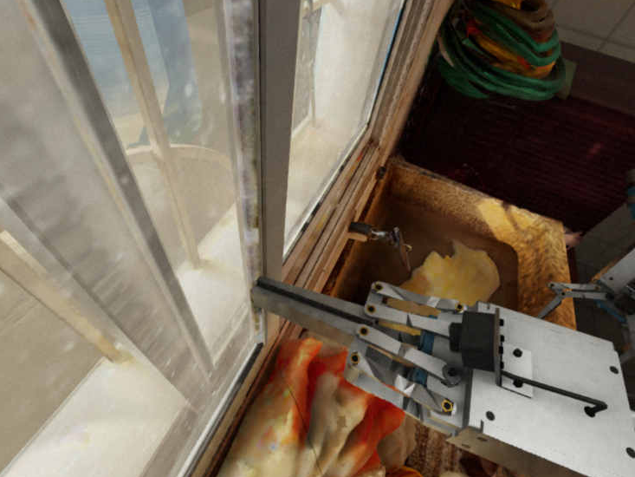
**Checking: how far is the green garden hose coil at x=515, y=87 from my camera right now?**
771 mm.

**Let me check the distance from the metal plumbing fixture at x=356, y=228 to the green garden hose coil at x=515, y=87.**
559 mm.

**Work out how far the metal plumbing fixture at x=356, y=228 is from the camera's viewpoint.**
633 mm.

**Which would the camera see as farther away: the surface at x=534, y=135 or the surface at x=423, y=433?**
The surface at x=534, y=135.

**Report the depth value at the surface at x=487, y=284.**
800 mm.

